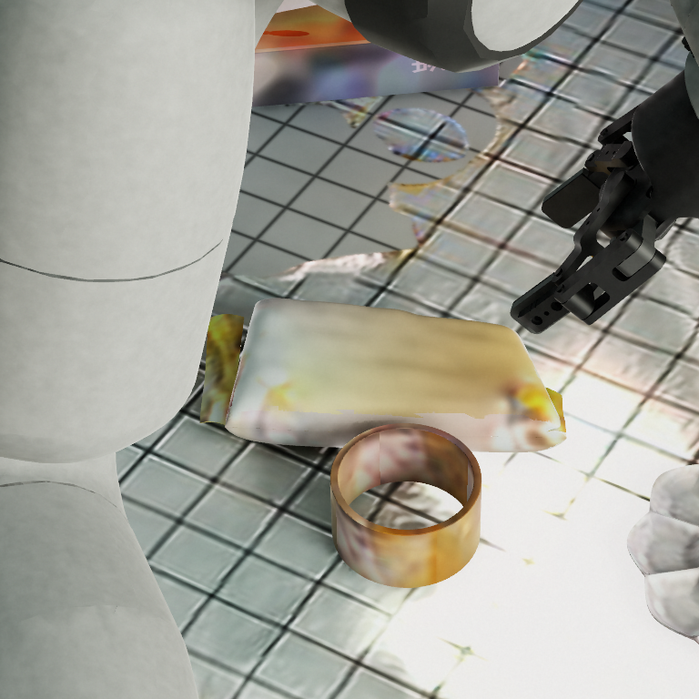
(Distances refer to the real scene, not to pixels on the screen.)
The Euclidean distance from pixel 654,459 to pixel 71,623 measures 0.7 m.
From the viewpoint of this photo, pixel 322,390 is 1.4 m away.
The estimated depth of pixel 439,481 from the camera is 1.4 m.
